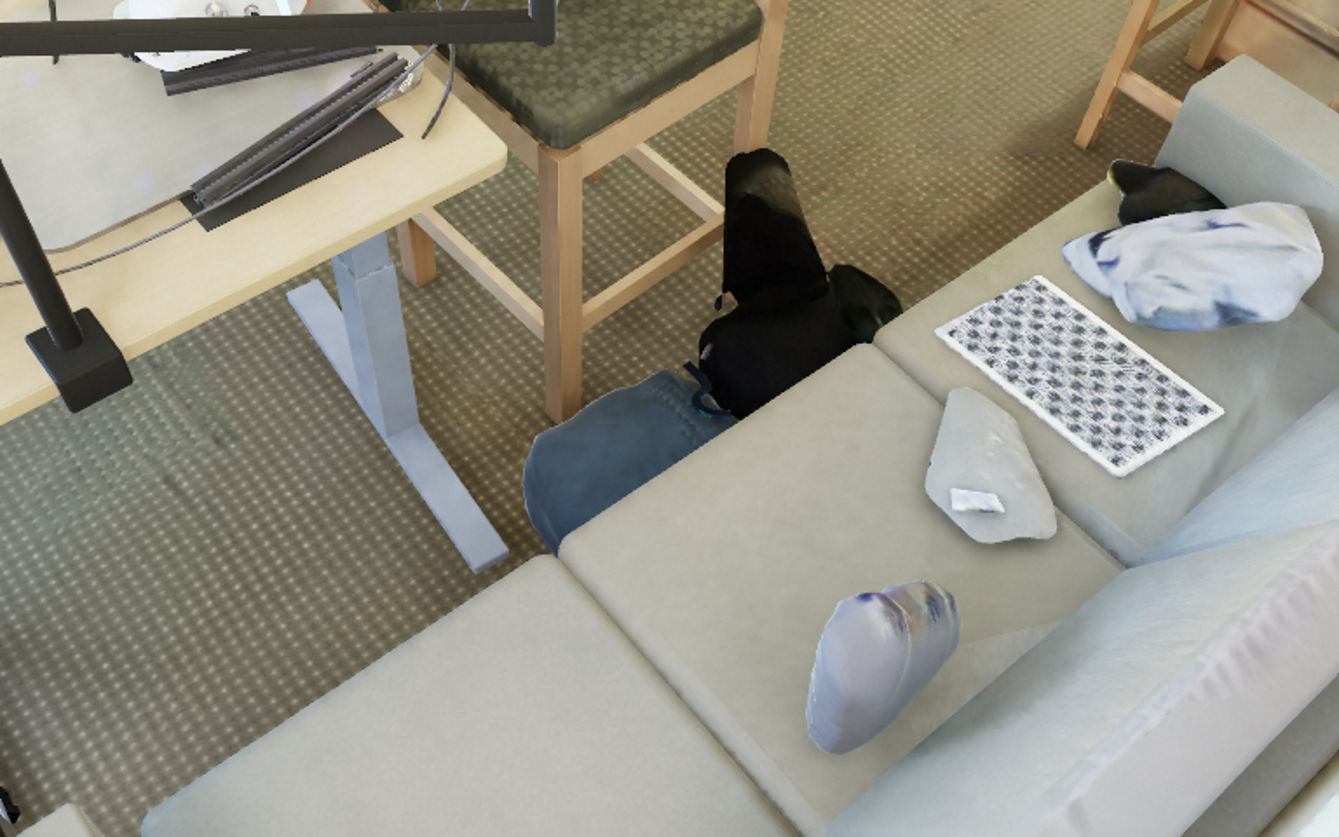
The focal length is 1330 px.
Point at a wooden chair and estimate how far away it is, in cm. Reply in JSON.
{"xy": [1113, 82], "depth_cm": 274.1}
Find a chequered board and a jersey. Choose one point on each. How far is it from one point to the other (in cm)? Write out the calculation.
Chequered board: pixel (1066, 386), depth ≈ 189.6 cm
Jersey: pixel (1162, 276), depth ≈ 192.0 cm
Gap in the image plane ≈ 21.5 cm
Depth gap = 192.0 - 189.6 = 2.4 cm
Total distance = √(gap in the image plane² + depth gap²) = √(21.5² + 2.4²) = 21.6 cm
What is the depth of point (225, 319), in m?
2.466
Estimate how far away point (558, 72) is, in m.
1.865
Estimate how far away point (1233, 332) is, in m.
1.981
